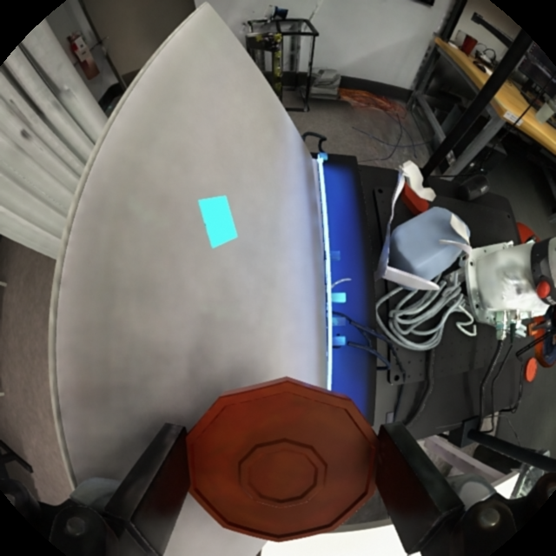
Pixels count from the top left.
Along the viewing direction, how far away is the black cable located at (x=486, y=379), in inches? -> approx. 11.8 inches
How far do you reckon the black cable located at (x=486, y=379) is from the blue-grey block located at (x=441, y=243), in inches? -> approx. 11.0 inches
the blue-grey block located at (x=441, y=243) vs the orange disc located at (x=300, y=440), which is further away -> the blue-grey block
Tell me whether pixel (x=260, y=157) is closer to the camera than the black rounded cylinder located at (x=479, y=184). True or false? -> true
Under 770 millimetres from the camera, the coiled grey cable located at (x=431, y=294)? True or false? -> true
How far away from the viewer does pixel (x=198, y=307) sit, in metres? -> approx. 0.088 metres
